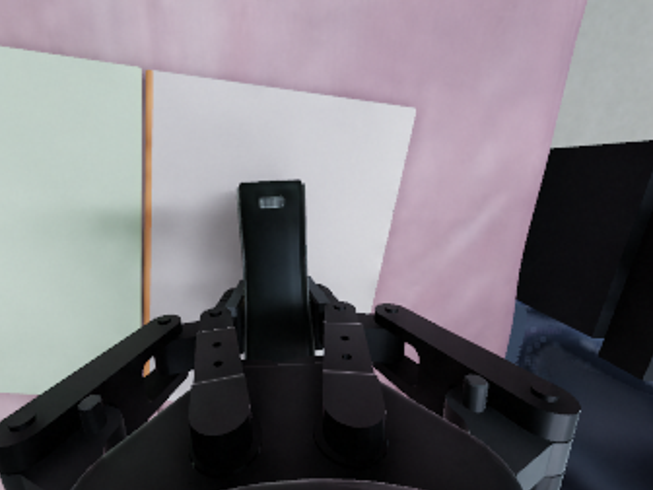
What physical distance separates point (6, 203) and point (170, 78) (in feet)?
0.39

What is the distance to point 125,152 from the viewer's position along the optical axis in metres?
0.14

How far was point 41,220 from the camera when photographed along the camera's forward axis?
138mm

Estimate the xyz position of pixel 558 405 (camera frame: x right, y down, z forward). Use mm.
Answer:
(48, 35, 74)

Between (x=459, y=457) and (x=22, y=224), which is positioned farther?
(x=22, y=224)

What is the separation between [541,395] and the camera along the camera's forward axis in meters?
0.07

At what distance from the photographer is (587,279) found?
26.4 centimetres

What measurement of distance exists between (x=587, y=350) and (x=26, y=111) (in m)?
0.56

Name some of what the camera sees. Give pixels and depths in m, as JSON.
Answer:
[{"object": "black stapler", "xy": [263, 220], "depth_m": 0.118}]

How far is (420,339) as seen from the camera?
0.320 ft

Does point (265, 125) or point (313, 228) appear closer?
point (265, 125)

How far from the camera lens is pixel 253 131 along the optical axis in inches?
6.24

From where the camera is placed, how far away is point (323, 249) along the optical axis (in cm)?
18.5

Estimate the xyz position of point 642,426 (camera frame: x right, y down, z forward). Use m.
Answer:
(0.287, 0.173, 0.339)

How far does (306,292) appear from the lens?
0.12 meters

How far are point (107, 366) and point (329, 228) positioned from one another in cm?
13.5

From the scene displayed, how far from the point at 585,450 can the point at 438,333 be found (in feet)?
1.40

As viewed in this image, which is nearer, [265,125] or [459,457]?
[459,457]
